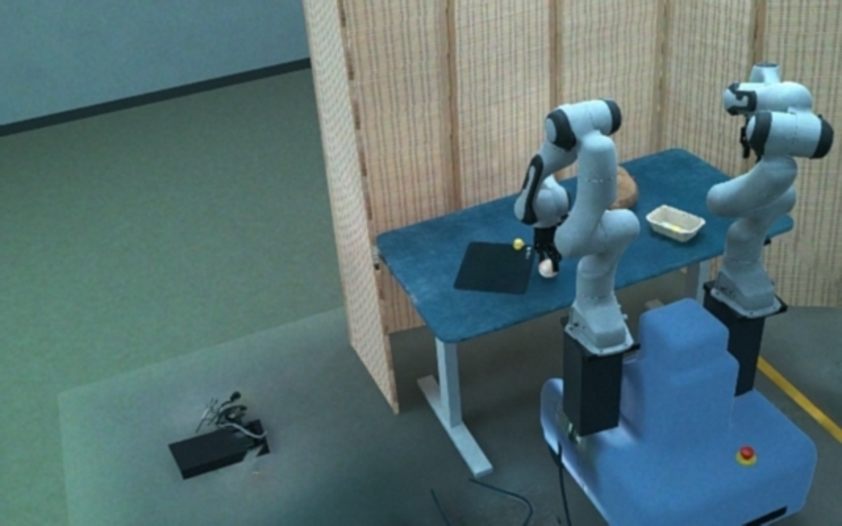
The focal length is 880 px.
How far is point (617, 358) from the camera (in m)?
2.736
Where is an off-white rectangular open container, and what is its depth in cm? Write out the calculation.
Location: (684, 220)
Opposite edges: (650, 213), (697, 232)
Size in the image = √((697 - 650)² + (232 - 213)²) = 51 px
Real size ≈ 17.9 cm
Distance = focal length × real size / size in the image = 880 × 17.9 / 51 = 308.9 cm
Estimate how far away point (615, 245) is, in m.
2.515
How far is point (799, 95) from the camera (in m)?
2.332
